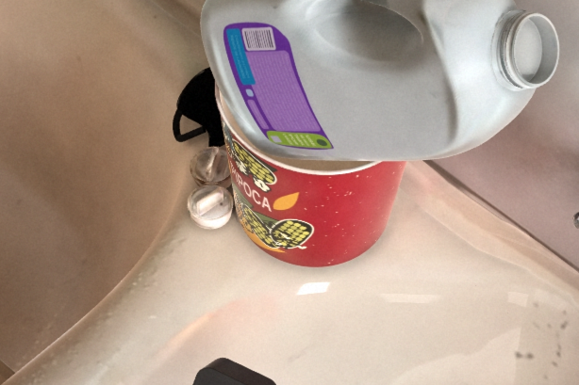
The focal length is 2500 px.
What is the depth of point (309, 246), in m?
1.970
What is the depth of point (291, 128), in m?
1.868
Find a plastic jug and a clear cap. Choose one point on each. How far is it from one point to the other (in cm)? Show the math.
Plastic jug: at (333, 87), depth: about 180.8 cm
Clear cap: at (206, 203), depth: about 201.7 cm
Offset across the image: about 13.1 cm
Depth offset = 201.7 - 180.8 = 20.9 cm
Straight-line distance = sqrt(offset across the image^2 + depth offset^2) = sqrt(13.1^2 + 20.9^2) = 24.7 cm
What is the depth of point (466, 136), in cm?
175.0
